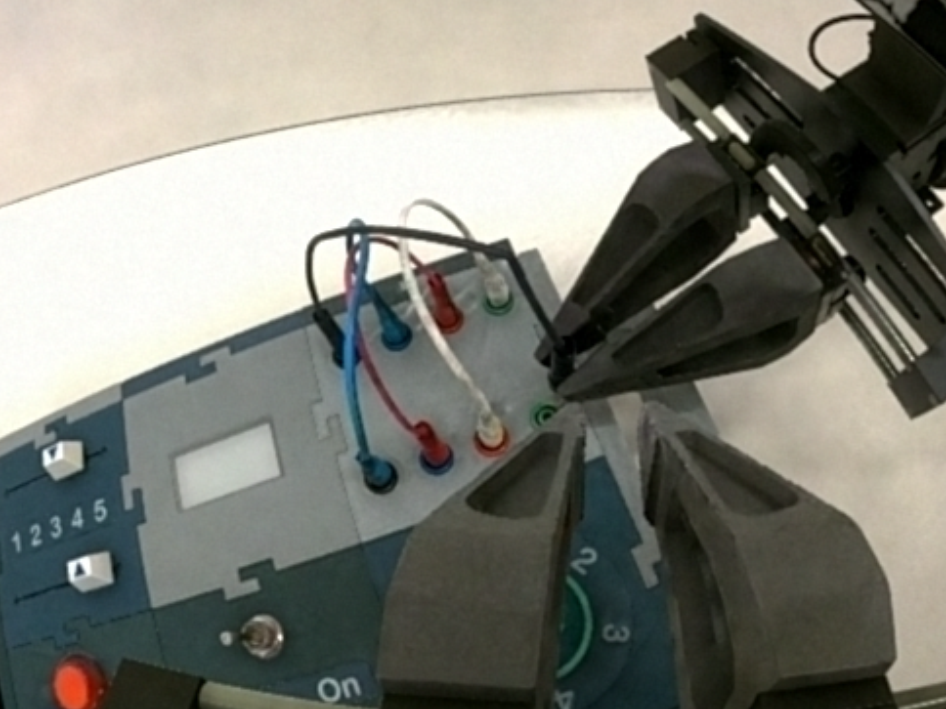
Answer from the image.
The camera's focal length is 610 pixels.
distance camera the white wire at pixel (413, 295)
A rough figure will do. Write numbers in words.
sixteen centimetres
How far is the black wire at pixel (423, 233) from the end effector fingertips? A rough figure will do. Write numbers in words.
seven centimetres
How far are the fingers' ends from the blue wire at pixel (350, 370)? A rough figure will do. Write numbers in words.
seven centimetres
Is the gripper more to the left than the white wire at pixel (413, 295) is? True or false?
false
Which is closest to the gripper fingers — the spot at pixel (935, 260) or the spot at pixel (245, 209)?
the spot at pixel (935, 260)
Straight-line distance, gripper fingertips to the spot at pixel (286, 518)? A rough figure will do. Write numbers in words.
fifteen centimetres
